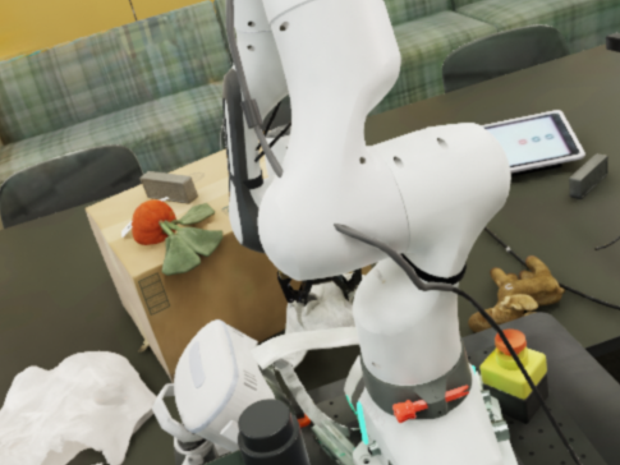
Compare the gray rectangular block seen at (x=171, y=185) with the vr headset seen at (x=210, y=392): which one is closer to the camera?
The vr headset
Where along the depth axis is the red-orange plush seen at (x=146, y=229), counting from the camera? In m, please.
Roughly 1.26 m
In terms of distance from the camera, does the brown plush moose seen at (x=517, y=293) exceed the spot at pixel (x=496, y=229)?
No
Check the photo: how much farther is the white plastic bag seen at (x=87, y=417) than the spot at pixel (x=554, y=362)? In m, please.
Roughly 0.23 m
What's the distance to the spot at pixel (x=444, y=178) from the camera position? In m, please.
Roughly 0.65 m
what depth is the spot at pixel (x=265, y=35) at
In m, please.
Roughly 0.83 m
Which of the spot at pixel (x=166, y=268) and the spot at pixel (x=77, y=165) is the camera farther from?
The spot at pixel (x=77, y=165)
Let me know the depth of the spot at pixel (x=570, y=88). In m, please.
Roughly 2.12 m
